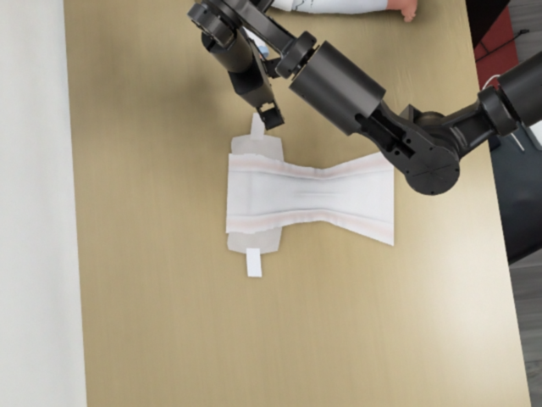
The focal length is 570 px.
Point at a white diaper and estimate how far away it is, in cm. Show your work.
Location: (260, 163)
Opposite edges: (227, 194), (393, 194)
Size in the image = 393 − 227 = 166 px
True size ≈ 31.9 cm
Distance from the camera = focal length × true size ÷ size in the image = 570 × 31.9 ÷ 166 = 109.5 cm
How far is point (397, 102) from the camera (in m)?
1.11
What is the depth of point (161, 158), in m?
1.13
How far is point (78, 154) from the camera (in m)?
1.14
